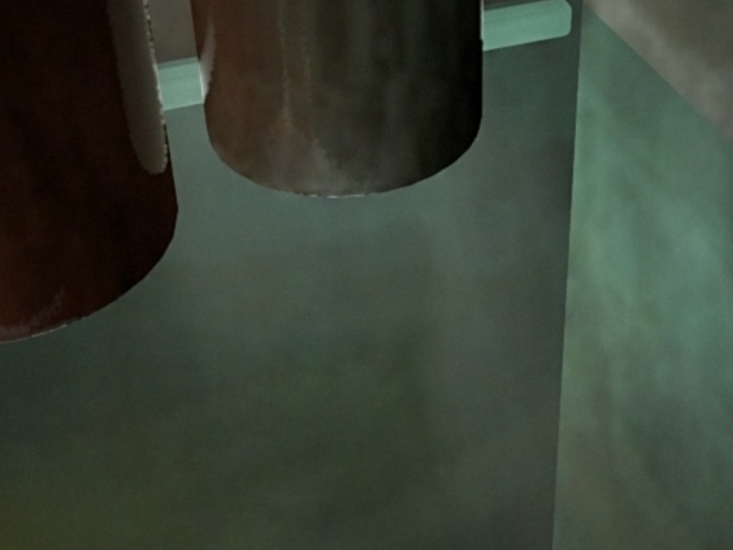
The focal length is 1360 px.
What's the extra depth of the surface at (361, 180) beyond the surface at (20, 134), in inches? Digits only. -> 2.9
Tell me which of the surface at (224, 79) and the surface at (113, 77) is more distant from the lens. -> surface at (224, 79)
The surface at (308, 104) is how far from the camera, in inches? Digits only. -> 14.4
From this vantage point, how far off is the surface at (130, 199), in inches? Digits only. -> 13.3
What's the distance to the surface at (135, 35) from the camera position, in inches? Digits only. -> 12.9
